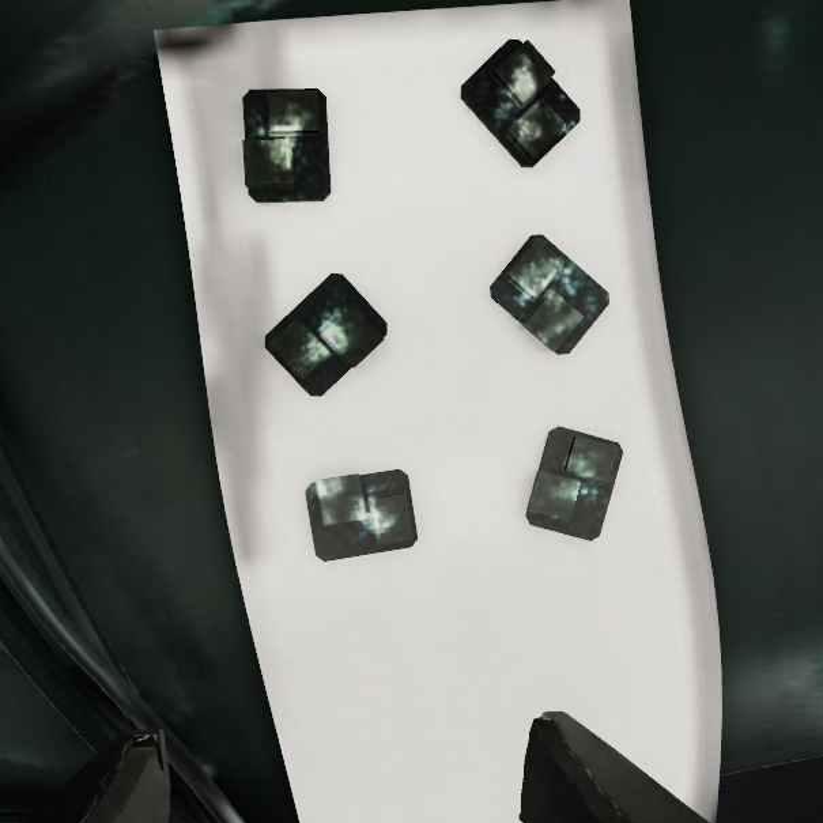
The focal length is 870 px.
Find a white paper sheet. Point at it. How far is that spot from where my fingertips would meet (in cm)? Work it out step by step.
Where the fingertips would meet: at (345, 767), depth ≈ 9.9 cm
White paper sheet: at (429, 727), depth ≈ 17.6 cm
Forward = object depth − fingertip depth = 17.6 − 9.9 = 7.7 cm
Right of the fingertips ≈ 1.4 cm
Down from the fingertips ≈ 1.3 cm
Straight-line distance = √(forward² + right² + down²) = √(7.7² + 1.4² + 1.3²) = 7.9 cm
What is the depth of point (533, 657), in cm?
17.7
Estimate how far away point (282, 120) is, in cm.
16.2
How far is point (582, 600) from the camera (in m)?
0.177
